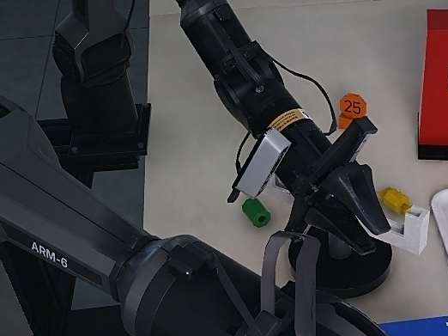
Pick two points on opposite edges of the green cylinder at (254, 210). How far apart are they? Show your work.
Actual span ~ 4.3 cm
Edges: (246, 200), (266, 225)
Apparent span = sqrt((266 - 246)**2 + (225 - 200)**2) = 32 px
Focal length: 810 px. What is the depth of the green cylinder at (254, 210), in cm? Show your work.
Distance from the camera = focal length * actual span / apparent span = 810 * 4.3 / 32 = 108.8 cm
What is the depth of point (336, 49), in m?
1.406
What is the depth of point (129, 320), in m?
0.375
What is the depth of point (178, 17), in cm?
149.7
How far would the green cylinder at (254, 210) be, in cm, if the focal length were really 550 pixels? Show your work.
Distance from the camera = focal length * actual span / apparent span = 550 * 4.3 / 32 = 73.9 cm
